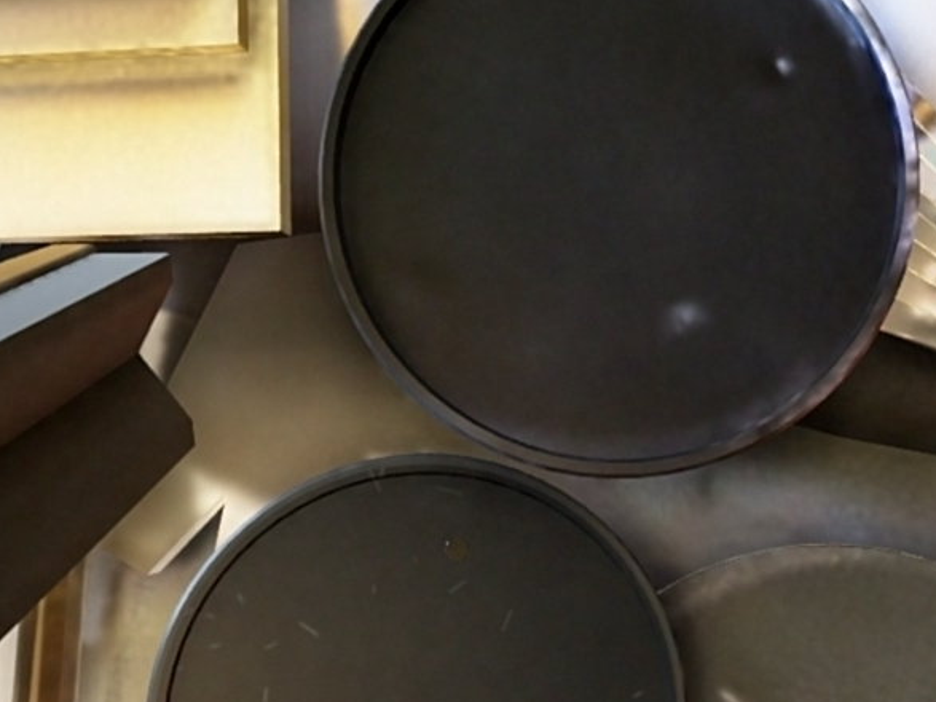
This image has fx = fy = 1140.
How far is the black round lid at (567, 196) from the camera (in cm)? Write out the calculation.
Physical size: about 7.7 cm
Edges: (322, 232), (918, 146)
Size in pixels = sqrt((918 - 322)^2 + (232 - 146)^2) = 602 px
Distance from the camera = focal length * physical size / size in pixels = 1140 * 7.7 / 602 = 14.6 cm
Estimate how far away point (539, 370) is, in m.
0.146
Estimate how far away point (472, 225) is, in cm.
14.7
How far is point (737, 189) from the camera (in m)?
0.146
